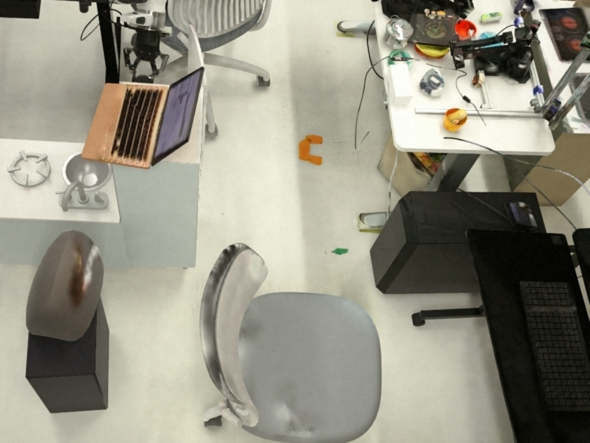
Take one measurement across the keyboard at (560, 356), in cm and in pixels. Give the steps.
Physical size ~ 39.7 cm
Opposite edges: (545, 281), (571, 411)
Size in the image = sqrt((571 - 545)**2 + (411 - 281)**2) = 133 px
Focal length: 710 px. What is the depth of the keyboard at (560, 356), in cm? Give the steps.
Distance = focal length * physical size / size in the image = 710 * 39.7 / 133 = 211.9 cm
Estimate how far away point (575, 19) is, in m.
2.881
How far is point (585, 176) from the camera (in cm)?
298.8
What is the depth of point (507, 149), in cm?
250.8
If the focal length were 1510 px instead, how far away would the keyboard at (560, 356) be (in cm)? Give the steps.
Distance = focal length * physical size / size in the image = 1510 * 39.7 / 133 = 450.7 cm
